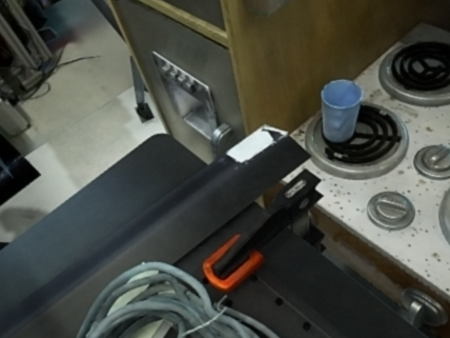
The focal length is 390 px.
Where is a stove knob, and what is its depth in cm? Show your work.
Position in the image: (390, 205)
Endpoints: (374, 208), (408, 208)
Size in pixels = 408 − 374 = 34 px
True size ≈ 3.8 cm
Depth = focal length × true size ÷ size in pixels = 390 × 3.8 ÷ 34 = 43.6 cm
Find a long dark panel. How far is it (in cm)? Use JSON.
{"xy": [184, 213], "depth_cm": 32.2}
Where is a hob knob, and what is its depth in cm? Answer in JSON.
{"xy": [436, 158], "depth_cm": 46.8}
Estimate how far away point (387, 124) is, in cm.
52.5
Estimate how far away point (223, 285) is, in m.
0.270
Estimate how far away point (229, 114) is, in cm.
50.3
